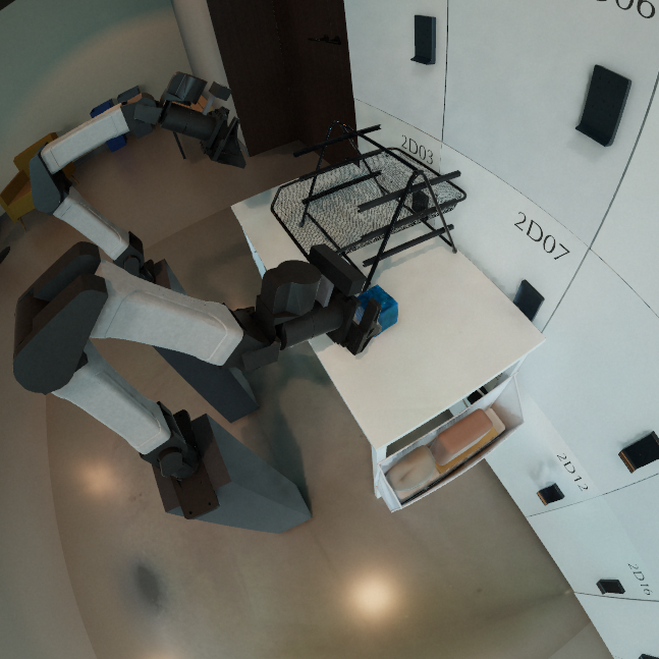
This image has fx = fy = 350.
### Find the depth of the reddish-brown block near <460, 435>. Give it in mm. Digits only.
653

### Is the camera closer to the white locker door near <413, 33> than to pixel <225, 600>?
yep

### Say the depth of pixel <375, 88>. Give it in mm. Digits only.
745

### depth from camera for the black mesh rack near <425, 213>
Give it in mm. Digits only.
615

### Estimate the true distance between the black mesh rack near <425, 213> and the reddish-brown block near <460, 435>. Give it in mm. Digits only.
440

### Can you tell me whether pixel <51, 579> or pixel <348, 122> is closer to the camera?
pixel <51, 579>

